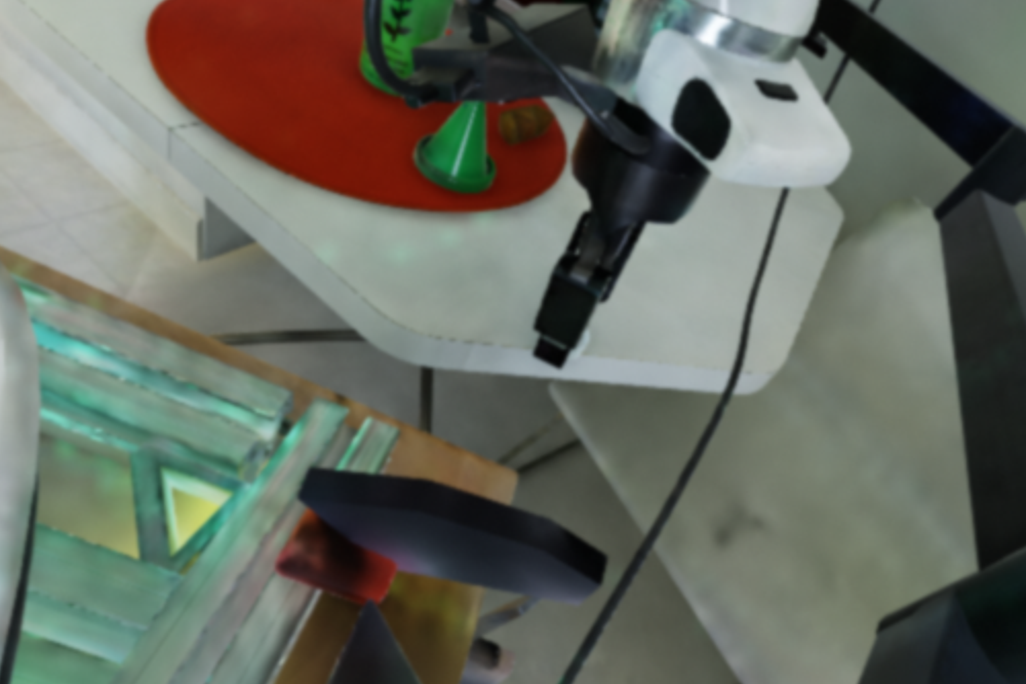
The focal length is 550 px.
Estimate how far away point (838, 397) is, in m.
0.87
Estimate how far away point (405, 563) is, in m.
0.19
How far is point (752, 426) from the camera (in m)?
0.85
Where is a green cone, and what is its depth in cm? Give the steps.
Position in the image: (464, 130)
Opposite edges: (448, 119), (459, 193)
Apparent span = √((459 - 448)² + (193 - 119)²) = 75 px
True span ≈ 5.9 cm
Distance = focal length · true span / apparent span = 550 · 5.9 / 75 = 43.3 cm
